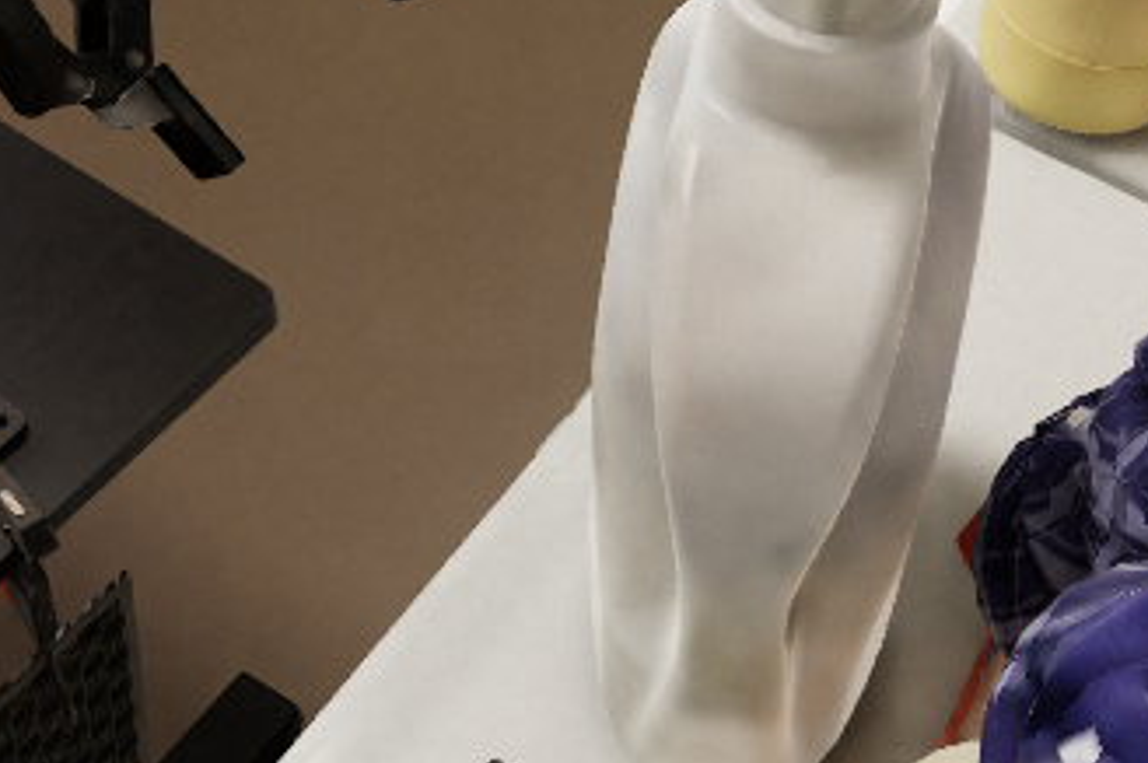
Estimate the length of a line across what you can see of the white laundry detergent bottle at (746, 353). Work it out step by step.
True size ≈ 9.9 cm
Endpoints: (595, 326), (951, 391)
Apparent size = √((951 − 595)² + (391 − 326)²) = 362 px
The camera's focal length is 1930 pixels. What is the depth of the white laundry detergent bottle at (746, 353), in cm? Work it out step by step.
Depth = focal length × true size / apparent size = 1930 × 9.9 / 362 = 52.8 cm
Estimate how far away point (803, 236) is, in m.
0.468
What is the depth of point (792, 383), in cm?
46.5
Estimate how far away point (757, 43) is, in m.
0.463
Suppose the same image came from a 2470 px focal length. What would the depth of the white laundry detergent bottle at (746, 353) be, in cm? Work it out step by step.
Depth = focal length × true size / apparent size = 2470 × 9.9 / 362 = 67.5 cm
